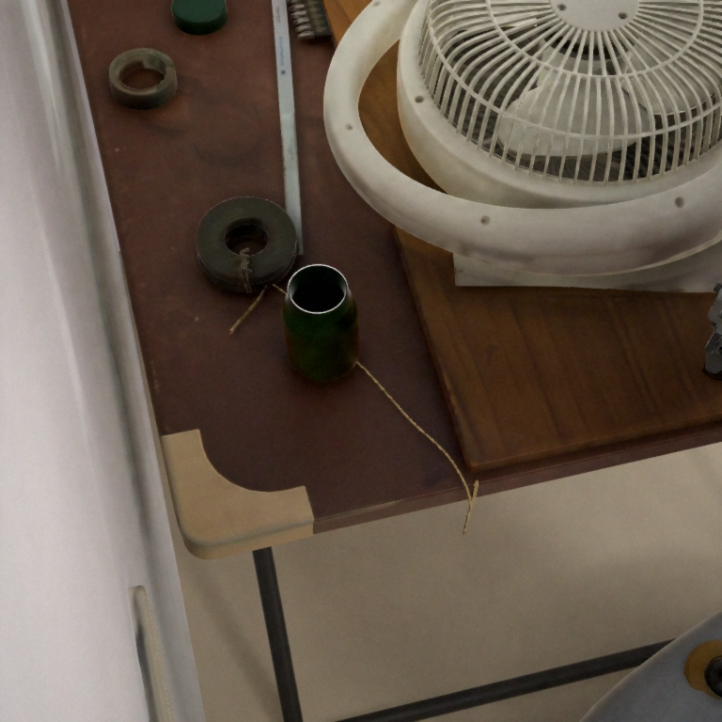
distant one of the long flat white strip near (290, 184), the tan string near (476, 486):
The long flat white strip.
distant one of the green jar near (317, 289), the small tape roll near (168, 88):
The small tape roll.
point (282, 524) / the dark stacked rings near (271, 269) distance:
178 millimeters.
